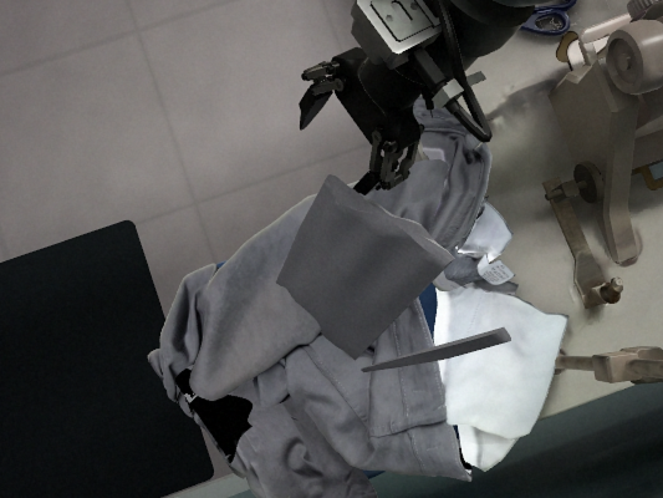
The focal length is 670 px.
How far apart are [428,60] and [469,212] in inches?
13.90

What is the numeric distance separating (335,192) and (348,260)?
7.5 cm

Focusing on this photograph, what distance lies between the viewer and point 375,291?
2.135ft

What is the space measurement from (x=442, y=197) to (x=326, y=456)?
329 millimetres

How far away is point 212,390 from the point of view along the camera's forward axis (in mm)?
748

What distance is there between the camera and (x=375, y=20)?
15.30 inches

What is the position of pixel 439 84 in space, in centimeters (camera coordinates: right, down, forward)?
(6.4, -9.8, 39.8)

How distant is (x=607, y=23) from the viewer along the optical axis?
765 mm

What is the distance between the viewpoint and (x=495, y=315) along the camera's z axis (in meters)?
0.767

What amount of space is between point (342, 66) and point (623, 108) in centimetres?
32.8

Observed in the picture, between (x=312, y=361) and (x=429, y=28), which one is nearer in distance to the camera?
(x=429, y=28)

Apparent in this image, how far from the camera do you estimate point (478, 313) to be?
2.539 feet

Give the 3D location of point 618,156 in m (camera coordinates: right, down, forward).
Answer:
(0.310, -0.100, 0.726)

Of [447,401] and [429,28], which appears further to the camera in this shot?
[447,401]

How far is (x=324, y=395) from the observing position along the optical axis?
0.756m

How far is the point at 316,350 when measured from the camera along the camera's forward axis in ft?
2.472

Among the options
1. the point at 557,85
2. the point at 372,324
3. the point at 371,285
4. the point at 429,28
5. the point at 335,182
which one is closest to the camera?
the point at 429,28
